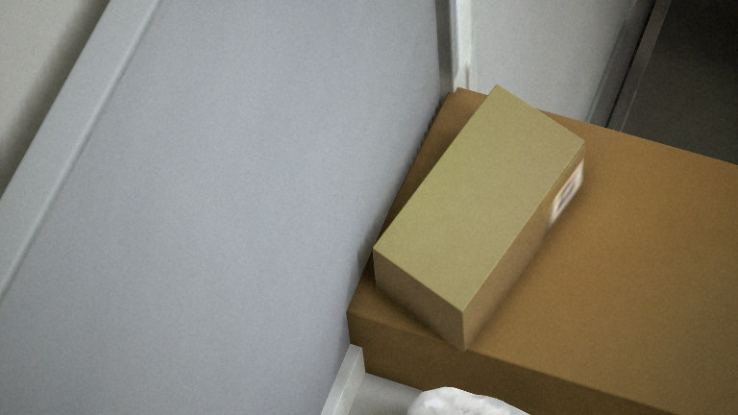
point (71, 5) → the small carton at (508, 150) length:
19.7 inches
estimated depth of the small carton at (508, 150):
54.3 inches
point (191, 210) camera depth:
40.6 inches
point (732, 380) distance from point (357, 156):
10.7 inches
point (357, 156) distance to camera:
51.4 inches
